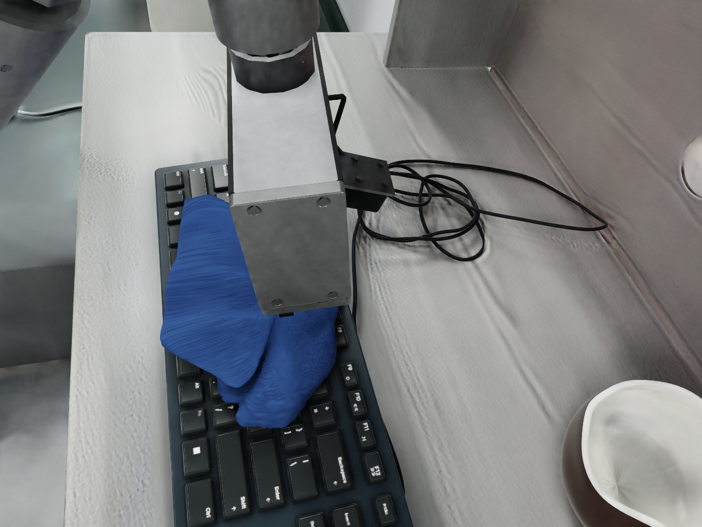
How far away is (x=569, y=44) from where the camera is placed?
56.2 cm

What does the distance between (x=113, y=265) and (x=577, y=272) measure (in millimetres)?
388

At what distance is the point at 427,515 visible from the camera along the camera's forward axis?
1.133ft

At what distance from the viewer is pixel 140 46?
61.0cm

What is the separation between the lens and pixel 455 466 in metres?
0.367

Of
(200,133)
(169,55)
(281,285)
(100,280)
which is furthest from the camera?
(169,55)

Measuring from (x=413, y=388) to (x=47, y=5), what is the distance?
315mm

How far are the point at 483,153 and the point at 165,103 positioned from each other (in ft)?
1.071

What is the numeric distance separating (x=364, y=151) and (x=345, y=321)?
8.78 inches

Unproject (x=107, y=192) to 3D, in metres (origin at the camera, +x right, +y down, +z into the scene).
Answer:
(-0.206, -0.060, 0.471)

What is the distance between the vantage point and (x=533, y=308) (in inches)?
18.12

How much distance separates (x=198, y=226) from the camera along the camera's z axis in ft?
1.363

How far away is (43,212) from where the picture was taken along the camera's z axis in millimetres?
986

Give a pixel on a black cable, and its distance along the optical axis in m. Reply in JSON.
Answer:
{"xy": [376, 236], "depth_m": 0.461}

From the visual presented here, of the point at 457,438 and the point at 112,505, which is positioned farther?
the point at 457,438

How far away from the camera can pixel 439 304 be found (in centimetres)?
44.8

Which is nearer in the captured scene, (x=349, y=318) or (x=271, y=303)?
(x=271, y=303)

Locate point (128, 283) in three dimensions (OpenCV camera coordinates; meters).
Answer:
(-0.167, 0.015, 0.418)
